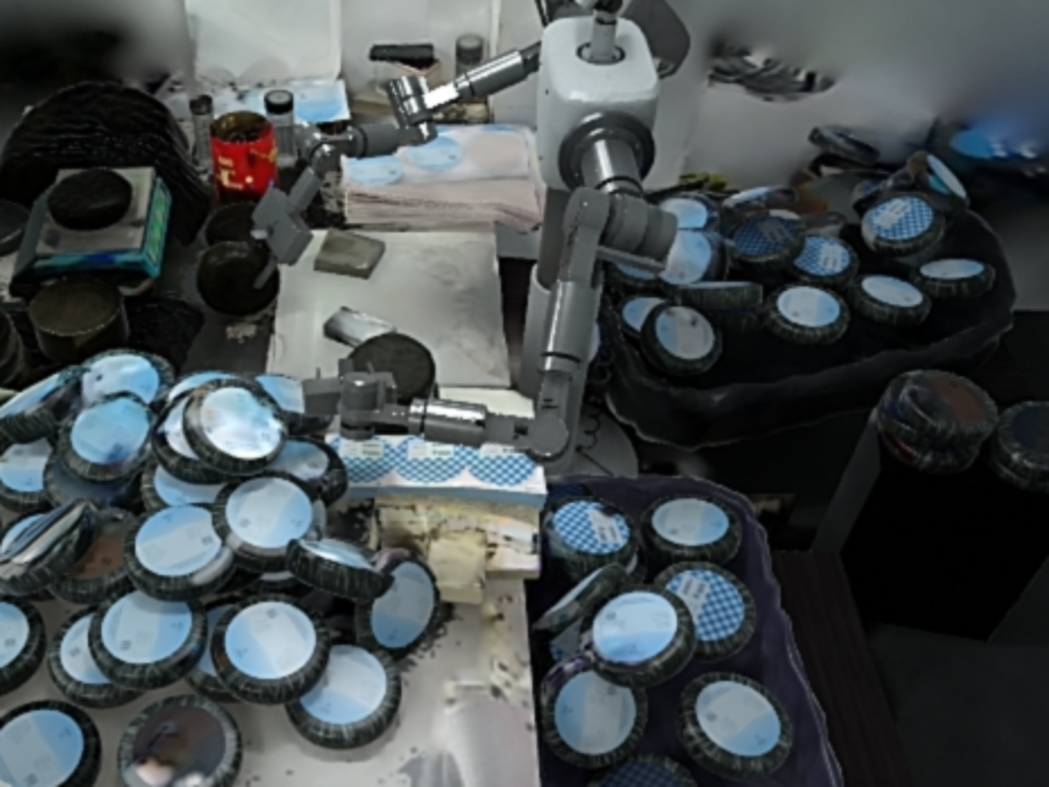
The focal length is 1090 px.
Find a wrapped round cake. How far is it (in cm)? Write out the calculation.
Pixel: (571, 713)
Edge pixels: (539, 688), (635, 742)
Size in pixels = √((635 - 539)² + (742 - 688)²) = 110 px
Real size ≈ 20.1 cm
Distance from the camera = focal length × real size / size in pixels = 1090 × 20.1 / 110 = 199.2 cm
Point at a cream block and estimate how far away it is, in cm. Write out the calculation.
Pixel: (459, 549)
Edge pixels: (453, 601), (459, 530)
Size in pixels = √((459 - 453)² + (601 - 530)²) = 71 px
Real size ≈ 13.5 cm
Distance from the camera = focal length × real size / size in pixels = 1090 × 13.5 / 71 = 207.3 cm
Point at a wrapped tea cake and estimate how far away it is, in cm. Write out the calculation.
Pixel: (118, 422)
Edge pixels: (73, 475), (145, 403)
Size in pixels = √((145 - 73)² + (475 - 403)²) = 102 px
Real size ≈ 19.2 cm
Distance from the camera = focal length × real size / size in pixels = 1090 × 19.2 / 102 = 205.2 cm
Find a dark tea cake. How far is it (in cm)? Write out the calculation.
Pixel: (240, 298)
Edge pixels: (194, 279), (279, 279)
Size in pixels = 279 - 194 = 85 px
Real size ≈ 19.0 cm
Distance from the camera = focal length × real size / size in pixels = 1090 × 19.0 / 85 = 243.6 cm
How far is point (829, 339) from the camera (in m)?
2.727
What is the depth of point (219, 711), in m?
1.789
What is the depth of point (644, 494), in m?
2.365
